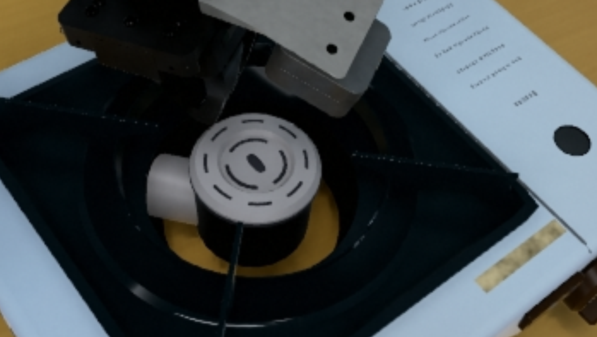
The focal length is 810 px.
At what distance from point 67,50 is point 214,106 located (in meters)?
0.10

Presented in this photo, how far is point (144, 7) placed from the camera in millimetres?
343

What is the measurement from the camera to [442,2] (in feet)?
1.65

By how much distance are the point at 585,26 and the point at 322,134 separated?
26.9cm

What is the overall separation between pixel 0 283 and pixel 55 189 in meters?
0.06

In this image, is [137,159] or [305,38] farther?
[137,159]

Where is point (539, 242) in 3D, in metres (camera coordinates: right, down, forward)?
(0.122, 0.037, 0.410)

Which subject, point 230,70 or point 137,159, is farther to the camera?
point 137,159

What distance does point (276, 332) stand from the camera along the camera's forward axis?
1.227 ft

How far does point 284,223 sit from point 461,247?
0.294 ft

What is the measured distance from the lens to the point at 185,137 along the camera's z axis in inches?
18.47

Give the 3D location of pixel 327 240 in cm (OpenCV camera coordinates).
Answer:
(1.8, 4.4, 49.3)

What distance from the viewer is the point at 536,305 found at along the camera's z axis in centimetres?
40.2

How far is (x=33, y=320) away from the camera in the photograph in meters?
0.36

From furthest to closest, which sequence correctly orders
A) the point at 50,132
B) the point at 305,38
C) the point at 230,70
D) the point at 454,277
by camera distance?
the point at 50,132
the point at 454,277
the point at 230,70
the point at 305,38

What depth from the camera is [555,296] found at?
405 millimetres

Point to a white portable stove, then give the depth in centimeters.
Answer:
(572,163), 44.0 centimeters

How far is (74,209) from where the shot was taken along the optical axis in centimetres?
40.2
